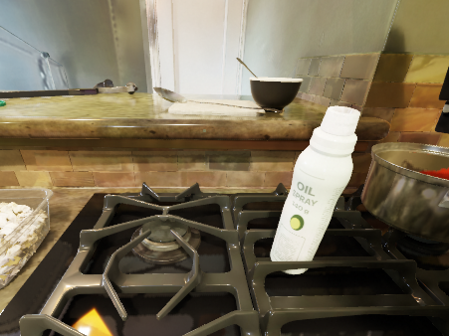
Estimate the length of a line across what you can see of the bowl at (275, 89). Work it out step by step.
Real size ≈ 9.7 cm
Edge pixels: (251, 93), (297, 93)
Size in pixels = 297 - 251 = 46 px
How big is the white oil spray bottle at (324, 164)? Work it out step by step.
Real size ≈ 17.3 cm
Edge pixels: (297, 261), (341, 106)
Size in pixels = sqrt((341 - 297)^2 + (261 - 106)^2) = 161 px
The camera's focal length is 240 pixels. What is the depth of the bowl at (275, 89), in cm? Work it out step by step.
Depth = focal length * real size / size in pixels = 240 * 9.7 / 46 = 50.6 cm
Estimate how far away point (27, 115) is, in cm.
43.7
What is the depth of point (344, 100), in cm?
57.2
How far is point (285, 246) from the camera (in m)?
0.288
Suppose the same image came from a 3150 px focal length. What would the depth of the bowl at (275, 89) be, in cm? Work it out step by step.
Depth = focal length * real size / size in pixels = 3150 * 9.7 / 46 = 664.2 cm
